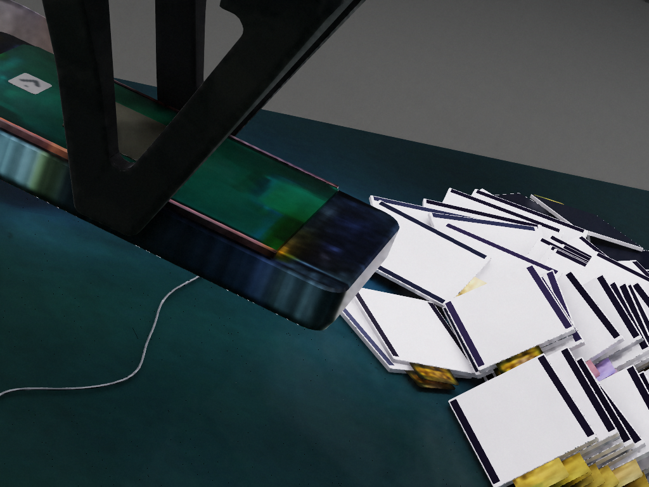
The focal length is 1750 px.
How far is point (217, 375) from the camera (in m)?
0.685
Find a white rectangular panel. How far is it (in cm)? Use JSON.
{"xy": [500, 310], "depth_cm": 78.7}
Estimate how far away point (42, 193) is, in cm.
37.5
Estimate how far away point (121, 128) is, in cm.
39.5
